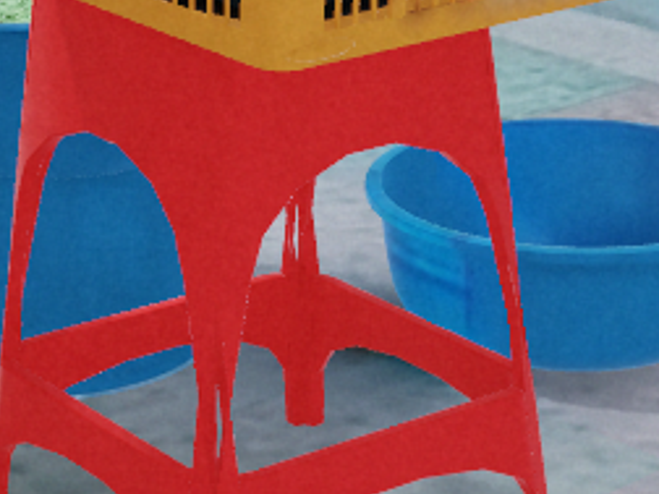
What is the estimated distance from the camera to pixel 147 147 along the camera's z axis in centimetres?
176.9

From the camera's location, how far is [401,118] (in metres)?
1.80

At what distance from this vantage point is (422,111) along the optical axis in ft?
5.94

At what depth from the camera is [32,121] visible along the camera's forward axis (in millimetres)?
1895

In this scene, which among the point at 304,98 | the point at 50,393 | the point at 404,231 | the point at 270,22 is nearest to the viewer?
the point at 270,22

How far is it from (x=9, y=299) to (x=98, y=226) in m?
0.30

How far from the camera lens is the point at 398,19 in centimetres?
168.2

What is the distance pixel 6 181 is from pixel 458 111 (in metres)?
0.55

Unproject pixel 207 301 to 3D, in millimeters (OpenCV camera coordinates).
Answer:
(-84, 38, 1746)

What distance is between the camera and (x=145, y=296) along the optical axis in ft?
7.56

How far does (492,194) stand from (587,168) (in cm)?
74.3

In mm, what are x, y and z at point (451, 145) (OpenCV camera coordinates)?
(88, -74, 1833)

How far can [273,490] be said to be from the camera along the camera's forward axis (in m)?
1.79

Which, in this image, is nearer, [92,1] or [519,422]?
[92,1]

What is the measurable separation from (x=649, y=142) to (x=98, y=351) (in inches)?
29.38

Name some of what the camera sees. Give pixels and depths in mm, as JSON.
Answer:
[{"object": "stool", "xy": [118, 77], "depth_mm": 1785}]

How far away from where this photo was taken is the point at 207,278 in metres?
1.74
